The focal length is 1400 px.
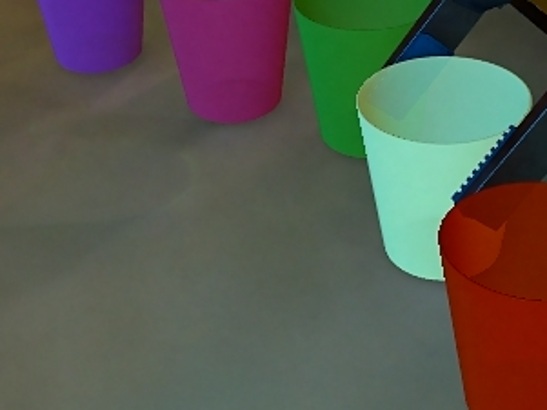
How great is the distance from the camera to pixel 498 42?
83.6 cm

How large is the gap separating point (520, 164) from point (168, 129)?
9.74 inches

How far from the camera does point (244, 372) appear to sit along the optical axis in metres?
0.608

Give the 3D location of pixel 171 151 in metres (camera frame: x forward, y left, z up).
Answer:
(0.757, 0.055, 0.029)

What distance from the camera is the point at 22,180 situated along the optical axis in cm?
74.1

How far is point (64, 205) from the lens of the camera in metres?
0.720

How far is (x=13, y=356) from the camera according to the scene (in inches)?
24.57

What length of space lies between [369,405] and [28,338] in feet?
0.522

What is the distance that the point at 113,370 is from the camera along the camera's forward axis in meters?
0.613

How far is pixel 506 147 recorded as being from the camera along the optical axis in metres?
0.586

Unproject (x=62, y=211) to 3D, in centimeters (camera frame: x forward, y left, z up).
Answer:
(71.6, 10.8, -0.3)

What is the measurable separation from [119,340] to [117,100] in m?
0.214

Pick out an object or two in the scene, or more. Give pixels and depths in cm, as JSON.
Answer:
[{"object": "purple cup", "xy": [106, 28], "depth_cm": 81.1}, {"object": "red cup", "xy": [546, 242], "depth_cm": 58.1}, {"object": "pink cup", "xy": [229, 68], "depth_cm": 74.9}]

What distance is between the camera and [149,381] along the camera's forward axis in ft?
1.989
